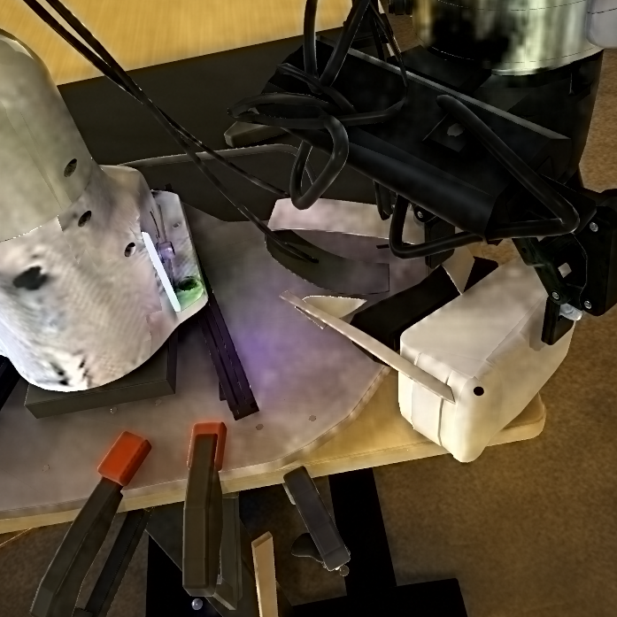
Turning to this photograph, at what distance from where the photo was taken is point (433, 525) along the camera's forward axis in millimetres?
1194

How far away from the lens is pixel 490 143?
20.0 cm

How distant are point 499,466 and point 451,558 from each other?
201 millimetres

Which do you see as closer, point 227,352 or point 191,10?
point 227,352

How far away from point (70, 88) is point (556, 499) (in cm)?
105.5

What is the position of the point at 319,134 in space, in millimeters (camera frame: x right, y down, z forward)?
(4, -71, 265)

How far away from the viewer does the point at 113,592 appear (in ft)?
1.670

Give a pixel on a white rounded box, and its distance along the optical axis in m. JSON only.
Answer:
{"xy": [454, 336], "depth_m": 0.432}

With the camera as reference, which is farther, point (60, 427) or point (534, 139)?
point (60, 427)

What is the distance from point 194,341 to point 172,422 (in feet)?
0.261

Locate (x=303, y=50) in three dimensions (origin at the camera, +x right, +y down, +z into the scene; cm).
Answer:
(-0.2, -11.1, 28.1)

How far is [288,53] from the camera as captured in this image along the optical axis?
0.885 metres

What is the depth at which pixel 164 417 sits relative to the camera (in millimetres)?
518

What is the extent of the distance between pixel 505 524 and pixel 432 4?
1.092 meters

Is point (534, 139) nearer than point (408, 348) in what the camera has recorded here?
Yes

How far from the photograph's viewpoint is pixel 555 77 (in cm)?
26.6

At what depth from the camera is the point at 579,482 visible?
120.1 centimetres

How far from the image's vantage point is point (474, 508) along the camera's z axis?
47.28 inches
